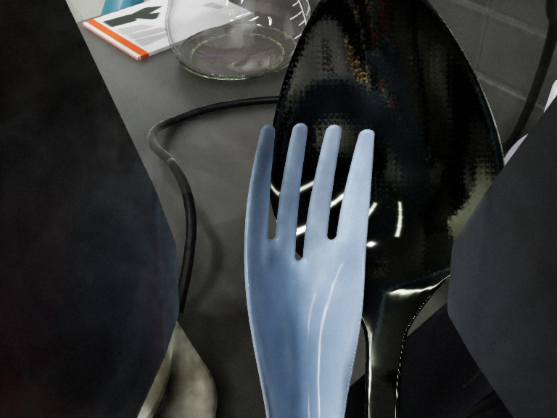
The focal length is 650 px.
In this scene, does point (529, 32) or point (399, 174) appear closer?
point (399, 174)

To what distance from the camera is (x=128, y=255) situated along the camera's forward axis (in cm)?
7.1

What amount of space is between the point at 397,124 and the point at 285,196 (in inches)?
1.43

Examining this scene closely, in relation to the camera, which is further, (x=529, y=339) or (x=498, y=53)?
(x=498, y=53)

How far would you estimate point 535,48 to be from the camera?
43.0 centimetres

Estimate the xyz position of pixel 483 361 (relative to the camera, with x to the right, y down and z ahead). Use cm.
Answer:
(2.7, 2.0, 8.4)

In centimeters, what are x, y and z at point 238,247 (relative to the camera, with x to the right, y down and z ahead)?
(-2.5, 2.4, 40.9)

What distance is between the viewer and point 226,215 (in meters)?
0.433

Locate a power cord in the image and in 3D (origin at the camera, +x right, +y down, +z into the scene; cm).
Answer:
[173, 169], at (-6.4, -2.4, 39.6)

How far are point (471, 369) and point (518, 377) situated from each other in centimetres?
10.5

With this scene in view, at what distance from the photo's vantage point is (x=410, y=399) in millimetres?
161

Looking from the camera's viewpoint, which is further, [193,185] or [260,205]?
[193,185]

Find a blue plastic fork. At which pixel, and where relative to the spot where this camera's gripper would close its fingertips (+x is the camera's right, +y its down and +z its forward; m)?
(292, 301), offset (-0.002, 0.010, 0.045)

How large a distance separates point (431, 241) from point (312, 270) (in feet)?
0.097

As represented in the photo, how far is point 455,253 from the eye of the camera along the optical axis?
97mm

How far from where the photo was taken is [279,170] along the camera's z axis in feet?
0.533

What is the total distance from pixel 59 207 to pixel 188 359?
0.930 ft

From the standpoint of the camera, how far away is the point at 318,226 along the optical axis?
0.145 metres

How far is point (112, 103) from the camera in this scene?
6.4 centimetres
